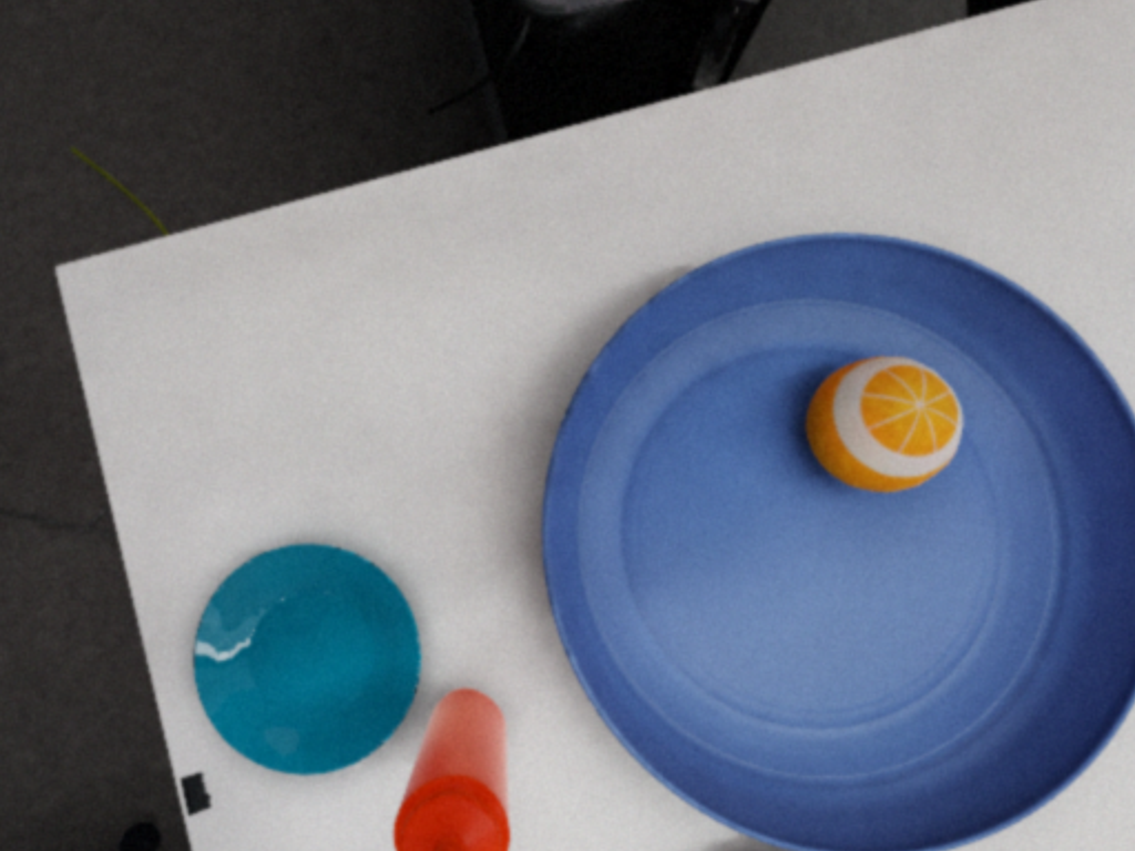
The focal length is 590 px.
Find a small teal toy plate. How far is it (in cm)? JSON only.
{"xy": [289, 643], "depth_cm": 26.6}
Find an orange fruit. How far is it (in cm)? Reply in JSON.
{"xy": [894, 444], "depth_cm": 23.2}
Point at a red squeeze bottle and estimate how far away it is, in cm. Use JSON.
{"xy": [462, 761], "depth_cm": 18.9}
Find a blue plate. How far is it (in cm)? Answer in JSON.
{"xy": [1005, 628], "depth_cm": 26.4}
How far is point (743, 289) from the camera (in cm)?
26.4
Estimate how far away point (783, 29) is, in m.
1.11
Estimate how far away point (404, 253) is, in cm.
28.1
